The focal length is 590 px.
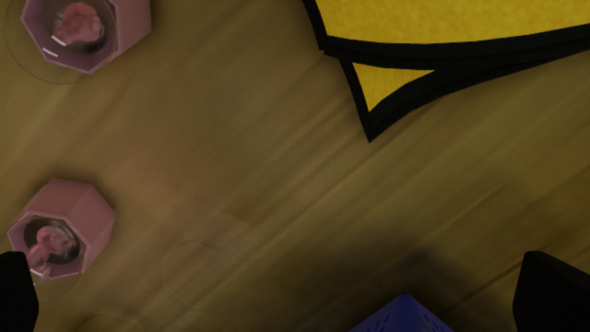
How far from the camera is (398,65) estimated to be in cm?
26.6

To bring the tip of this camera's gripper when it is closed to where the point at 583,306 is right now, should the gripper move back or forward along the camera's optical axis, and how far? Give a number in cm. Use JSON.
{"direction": "back", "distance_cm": 2.4}

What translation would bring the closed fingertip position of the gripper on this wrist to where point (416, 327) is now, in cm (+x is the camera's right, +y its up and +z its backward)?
(6.5, -6.2, -19.2)

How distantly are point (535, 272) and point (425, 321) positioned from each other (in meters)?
0.225

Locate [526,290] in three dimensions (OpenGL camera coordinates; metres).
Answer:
(0.041, -0.022, -0.105)

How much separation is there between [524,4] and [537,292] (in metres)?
0.183

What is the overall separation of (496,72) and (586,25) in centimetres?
4.1

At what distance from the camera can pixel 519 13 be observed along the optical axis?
252 millimetres

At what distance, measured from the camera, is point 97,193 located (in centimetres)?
32.9

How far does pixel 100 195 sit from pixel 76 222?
26 millimetres

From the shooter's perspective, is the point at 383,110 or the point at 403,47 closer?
the point at 403,47

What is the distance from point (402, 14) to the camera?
0.840 ft

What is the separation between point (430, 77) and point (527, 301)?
18.4 cm

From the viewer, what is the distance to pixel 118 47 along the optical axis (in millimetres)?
255

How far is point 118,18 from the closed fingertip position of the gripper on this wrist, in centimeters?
17.6

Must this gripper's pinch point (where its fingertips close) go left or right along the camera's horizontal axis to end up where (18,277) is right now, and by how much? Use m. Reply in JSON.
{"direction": "left", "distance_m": 0.045}

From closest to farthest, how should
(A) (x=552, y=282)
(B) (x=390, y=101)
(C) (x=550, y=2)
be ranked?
(A) (x=552, y=282)
(C) (x=550, y=2)
(B) (x=390, y=101)

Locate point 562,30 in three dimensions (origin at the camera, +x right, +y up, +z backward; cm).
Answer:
(11.5, 5.8, -25.4)

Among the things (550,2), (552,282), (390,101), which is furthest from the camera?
(390,101)

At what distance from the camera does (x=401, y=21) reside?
25.8cm

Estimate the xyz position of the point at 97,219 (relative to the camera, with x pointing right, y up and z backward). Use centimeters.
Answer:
(-10.7, -2.9, -32.2)

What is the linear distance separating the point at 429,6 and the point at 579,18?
63mm

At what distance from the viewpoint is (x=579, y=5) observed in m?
0.248

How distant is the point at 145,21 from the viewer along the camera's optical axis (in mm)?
273

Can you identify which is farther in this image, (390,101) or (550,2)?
(390,101)

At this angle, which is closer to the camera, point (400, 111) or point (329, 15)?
point (329, 15)

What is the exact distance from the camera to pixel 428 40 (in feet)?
0.855
